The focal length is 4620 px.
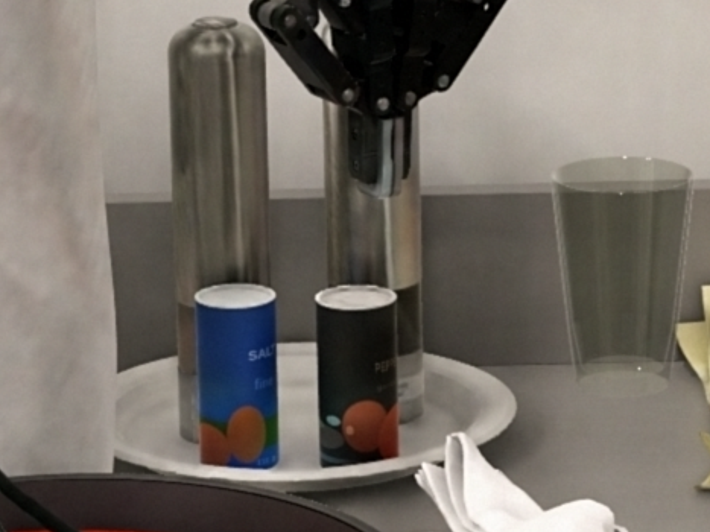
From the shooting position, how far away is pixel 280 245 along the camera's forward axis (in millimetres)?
2499

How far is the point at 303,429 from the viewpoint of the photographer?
2.41 meters

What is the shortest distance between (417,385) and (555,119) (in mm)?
182

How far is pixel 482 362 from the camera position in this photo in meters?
2.52

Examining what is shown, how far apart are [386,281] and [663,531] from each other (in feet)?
0.74

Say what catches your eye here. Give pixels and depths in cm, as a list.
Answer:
- clear drinking glass [630, 300]: 243.8 cm
- black spice shaker [344, 440]: 233.3 cm
- blue salt shaker [247, 389]: 233.2 cm
- silver pepper mill [207, 90]: 233.3 cm

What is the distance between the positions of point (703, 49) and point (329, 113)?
23.6cm

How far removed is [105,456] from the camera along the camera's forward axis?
228.0 centimetres

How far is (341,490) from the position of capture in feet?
7.63

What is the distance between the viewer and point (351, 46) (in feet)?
6.58

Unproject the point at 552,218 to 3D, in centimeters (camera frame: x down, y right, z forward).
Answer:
(-2.6, 10.7, 249.9)

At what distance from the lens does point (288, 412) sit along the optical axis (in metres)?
2.44

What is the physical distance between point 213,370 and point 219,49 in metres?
0.16

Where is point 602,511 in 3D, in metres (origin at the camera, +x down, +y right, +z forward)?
(0.108, 0.109, 2.038)

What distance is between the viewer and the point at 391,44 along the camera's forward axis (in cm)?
199.7
